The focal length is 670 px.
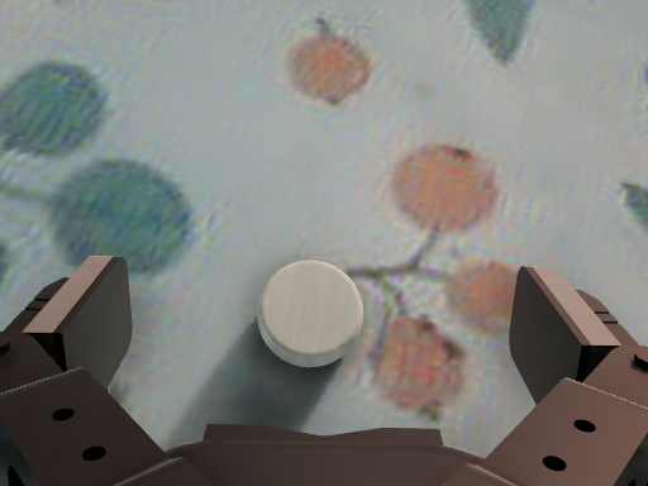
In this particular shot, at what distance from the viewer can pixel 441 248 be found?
6.63 inches

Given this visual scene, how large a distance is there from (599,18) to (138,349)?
16.2 centimetres

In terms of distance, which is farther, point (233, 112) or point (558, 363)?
point (233, 112)

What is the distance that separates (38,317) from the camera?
0.114m

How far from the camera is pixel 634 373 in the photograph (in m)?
0.099

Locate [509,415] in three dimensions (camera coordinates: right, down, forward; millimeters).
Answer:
(42, 40, 152)

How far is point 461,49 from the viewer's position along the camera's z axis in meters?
0.193

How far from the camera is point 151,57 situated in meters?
0.188

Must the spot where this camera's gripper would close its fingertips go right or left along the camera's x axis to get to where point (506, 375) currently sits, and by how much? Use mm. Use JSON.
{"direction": "right", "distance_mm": 43}

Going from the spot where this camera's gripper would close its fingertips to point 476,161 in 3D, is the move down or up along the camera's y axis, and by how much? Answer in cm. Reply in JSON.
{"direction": "up", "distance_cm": 3.3}

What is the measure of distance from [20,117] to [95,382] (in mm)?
119

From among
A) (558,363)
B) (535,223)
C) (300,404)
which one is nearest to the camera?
(558,363)

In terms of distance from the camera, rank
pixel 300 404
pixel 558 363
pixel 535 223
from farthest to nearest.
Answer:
pixel 535 223 → pixel 300 404 → pixel 558 363

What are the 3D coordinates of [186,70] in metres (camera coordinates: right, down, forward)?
(-0.039, -0.049, 0.187)

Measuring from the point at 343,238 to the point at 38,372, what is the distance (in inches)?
3.47

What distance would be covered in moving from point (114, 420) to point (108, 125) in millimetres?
119

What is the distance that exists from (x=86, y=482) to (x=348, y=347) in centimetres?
8.7

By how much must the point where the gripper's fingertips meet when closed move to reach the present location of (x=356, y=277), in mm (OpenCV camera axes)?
(8, -2, 11)

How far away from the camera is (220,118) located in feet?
0.594

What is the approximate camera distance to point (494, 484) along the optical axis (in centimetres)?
6.5

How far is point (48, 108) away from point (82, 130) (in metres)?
0.012

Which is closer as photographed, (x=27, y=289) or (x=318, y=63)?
(x=27, y=289)

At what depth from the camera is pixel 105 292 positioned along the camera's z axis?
131mm

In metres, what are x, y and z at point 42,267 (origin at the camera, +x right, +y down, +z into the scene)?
(-0.069, 0.006, 0.162)

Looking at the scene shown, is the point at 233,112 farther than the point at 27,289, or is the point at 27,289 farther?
the point at 233,112

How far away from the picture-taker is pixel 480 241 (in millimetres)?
170

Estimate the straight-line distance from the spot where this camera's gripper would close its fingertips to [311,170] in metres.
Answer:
0.038
